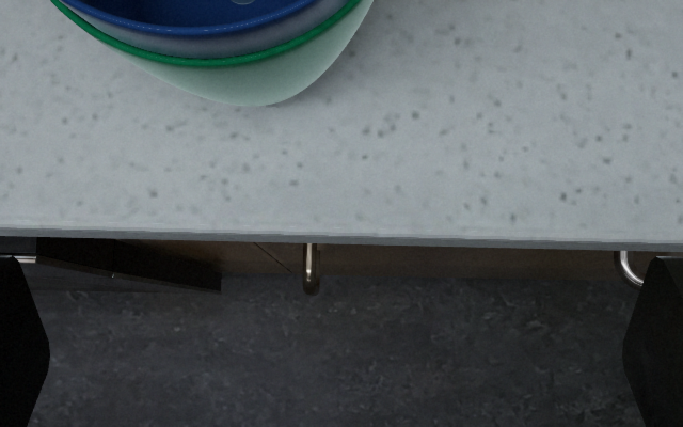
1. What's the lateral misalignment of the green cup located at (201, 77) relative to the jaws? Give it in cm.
Left 2.7 centimetres
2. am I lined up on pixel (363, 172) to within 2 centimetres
No
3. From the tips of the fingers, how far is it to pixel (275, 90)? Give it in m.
0.069 metres
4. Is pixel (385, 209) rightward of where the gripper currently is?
Yes
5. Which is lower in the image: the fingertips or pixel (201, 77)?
The fingertips
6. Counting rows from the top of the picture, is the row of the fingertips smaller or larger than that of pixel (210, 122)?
Larger
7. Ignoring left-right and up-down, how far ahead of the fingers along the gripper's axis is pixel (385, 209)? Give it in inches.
3.2 inches
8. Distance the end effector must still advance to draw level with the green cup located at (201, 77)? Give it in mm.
45 millimetres
